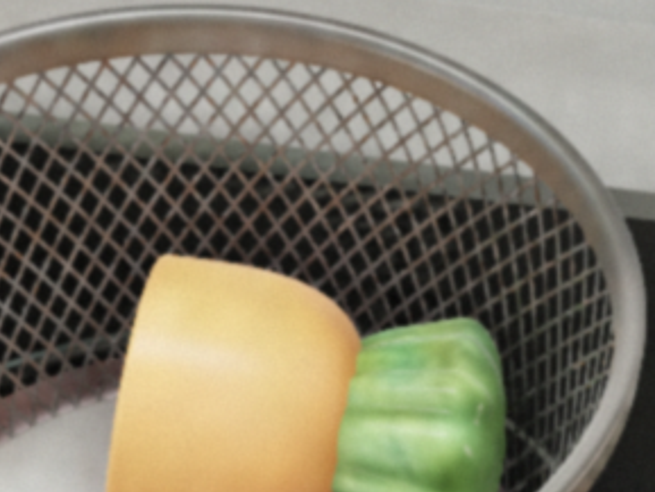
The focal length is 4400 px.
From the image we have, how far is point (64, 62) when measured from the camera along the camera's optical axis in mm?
546

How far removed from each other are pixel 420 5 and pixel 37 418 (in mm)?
102

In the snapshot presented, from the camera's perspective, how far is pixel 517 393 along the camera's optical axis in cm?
57.2

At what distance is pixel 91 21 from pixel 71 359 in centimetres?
5.4

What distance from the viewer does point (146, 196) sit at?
0.60 m

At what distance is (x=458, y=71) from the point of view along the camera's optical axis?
0.54 m

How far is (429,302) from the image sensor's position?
0.58m

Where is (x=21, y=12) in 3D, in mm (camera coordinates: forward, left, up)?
(636, 44, 34)

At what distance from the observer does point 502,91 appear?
533 mm

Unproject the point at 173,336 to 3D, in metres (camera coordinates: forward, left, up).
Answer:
(0.523, 0.018, -0.011)

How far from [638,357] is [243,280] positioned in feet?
0.19

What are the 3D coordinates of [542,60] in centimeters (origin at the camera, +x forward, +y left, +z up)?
(62.6, -3.1, 2.6)

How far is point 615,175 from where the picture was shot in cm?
60.8

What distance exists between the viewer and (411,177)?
60.2 centimetres

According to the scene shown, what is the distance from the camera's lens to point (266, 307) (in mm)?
528
